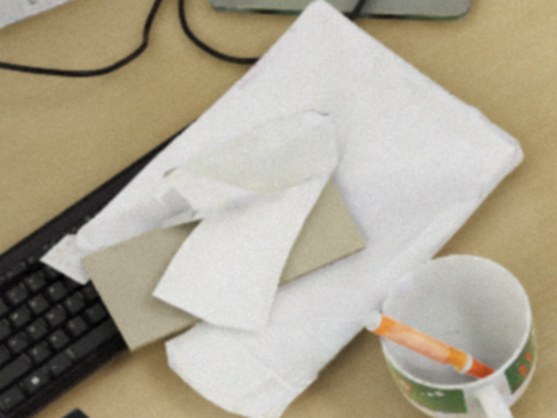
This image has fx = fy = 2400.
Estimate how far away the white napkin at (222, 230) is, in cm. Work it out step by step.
Actual size ≈ 16.9 cm
Endpoints: (187, 311), (272, 119)
Apparent size = √((272 - 187)² + (311 - 119)²) = 210 px
Depth = focal length · actual size / apparent size = 2400 · 16.9 / 210 = 193.1 cm
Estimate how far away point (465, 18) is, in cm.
210.9
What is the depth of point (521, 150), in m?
1.994
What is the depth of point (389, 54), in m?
2.019
